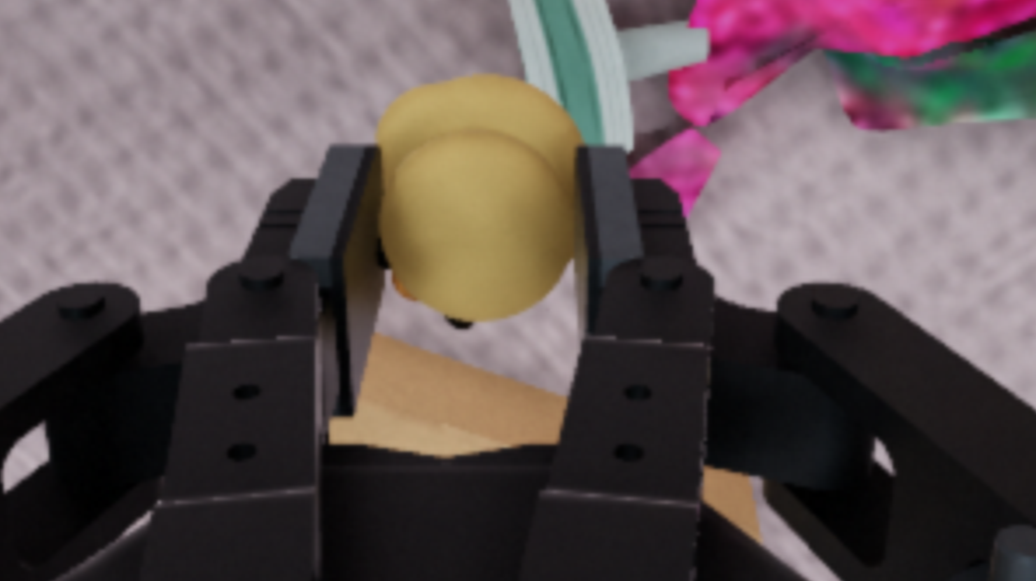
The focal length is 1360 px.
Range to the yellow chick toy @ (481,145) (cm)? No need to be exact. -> 18 centimeters
